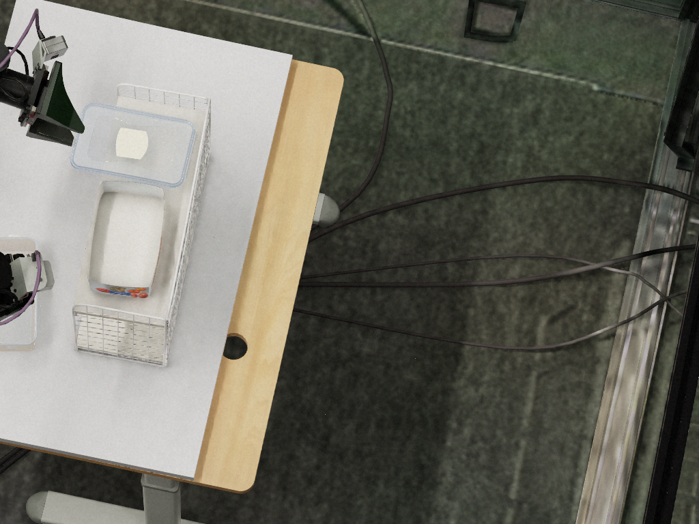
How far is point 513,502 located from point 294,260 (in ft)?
2.587

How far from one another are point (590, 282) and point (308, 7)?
814 mm

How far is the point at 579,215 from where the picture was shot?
16.961 feet

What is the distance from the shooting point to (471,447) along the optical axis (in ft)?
16.363

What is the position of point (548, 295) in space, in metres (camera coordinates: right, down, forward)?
(0.394, 0.066, 5.107)

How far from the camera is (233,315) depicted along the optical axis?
174.26 inches

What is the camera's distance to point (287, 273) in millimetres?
4458

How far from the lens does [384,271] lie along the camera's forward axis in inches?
200.90

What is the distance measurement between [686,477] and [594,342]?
1.052ft

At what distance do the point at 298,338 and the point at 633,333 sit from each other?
65.9 centimetres

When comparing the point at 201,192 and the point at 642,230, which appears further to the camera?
the point at 642,230

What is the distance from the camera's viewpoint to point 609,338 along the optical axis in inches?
200.09

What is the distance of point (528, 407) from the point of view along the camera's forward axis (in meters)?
5.023

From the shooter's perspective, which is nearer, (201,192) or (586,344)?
(201,192)

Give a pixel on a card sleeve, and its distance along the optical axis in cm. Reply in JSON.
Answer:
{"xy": [106, 290], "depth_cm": 417.6}

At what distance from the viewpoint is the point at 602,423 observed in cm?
499.9

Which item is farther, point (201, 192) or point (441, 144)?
point (441, 144)

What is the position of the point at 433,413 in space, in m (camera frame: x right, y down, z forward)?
(0.162, 0.293, 5.007)
